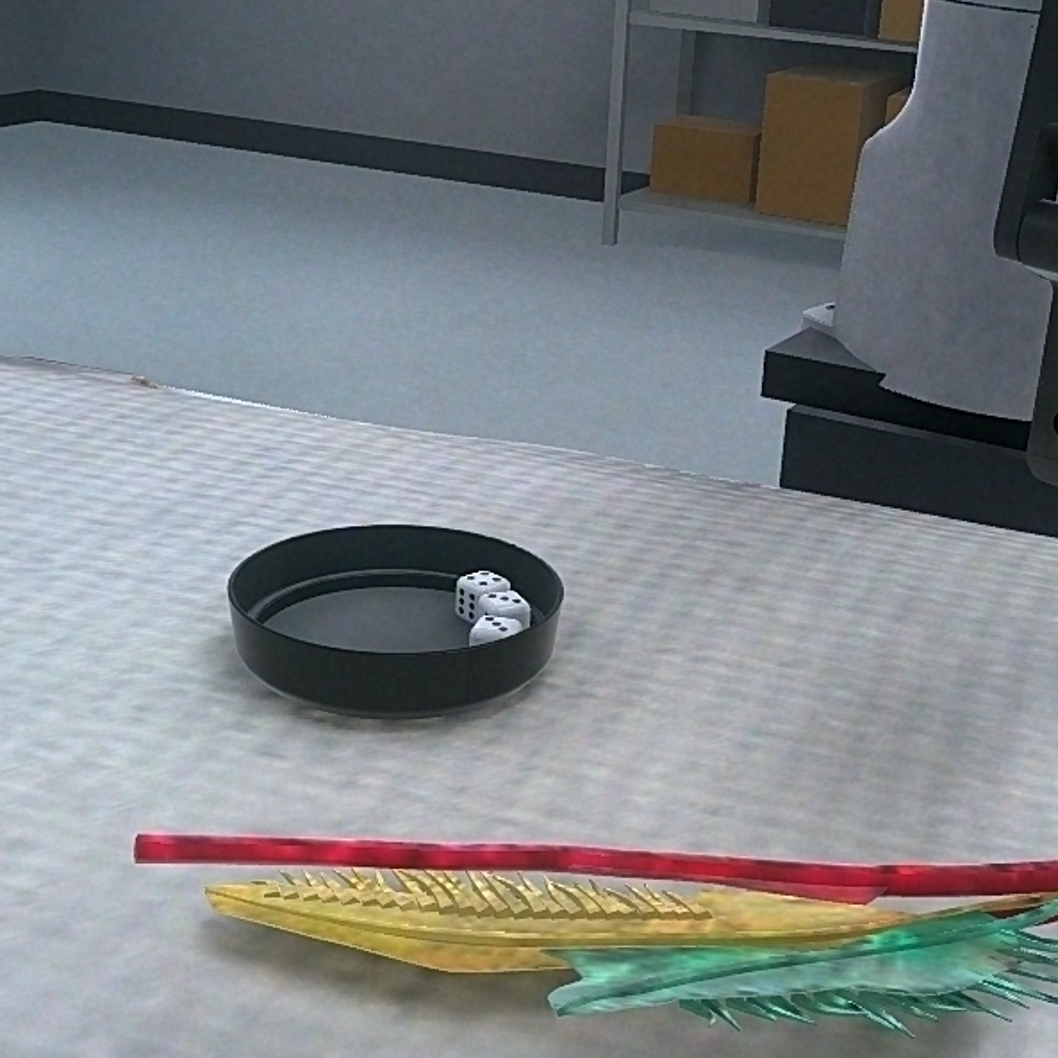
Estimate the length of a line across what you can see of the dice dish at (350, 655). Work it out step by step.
Real span: about 7.7 cm
Opposite edges: (232, 622), (557, 622)
Apparent span = 557 - 232 = 325 px
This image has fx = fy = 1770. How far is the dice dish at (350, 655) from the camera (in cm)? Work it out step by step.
Depth = focal length * real span / apparent span = 1770 * 7.7 / 325 = 41.9 cm
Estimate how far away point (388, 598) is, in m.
0.470
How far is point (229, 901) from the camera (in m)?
0.324
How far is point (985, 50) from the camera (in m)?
0.621
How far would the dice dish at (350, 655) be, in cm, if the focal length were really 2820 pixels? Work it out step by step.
Depth = focal length * real span / apparent span = 2820 * 7.7 / 325 = 66.8 cm
